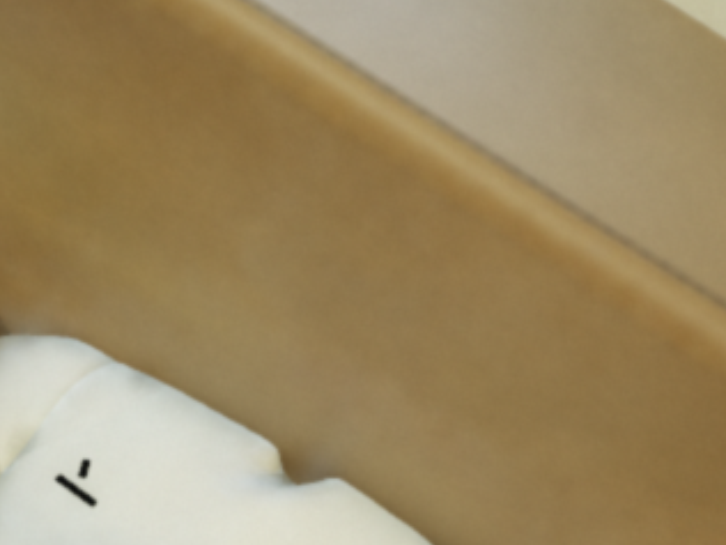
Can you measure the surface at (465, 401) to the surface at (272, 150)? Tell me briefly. approx 97mm
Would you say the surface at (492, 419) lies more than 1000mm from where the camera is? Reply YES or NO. NO
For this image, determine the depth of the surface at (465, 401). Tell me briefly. 477mm, roughly.
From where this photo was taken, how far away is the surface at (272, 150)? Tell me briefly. Close to 446mm.
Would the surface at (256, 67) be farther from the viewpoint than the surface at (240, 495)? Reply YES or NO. NO
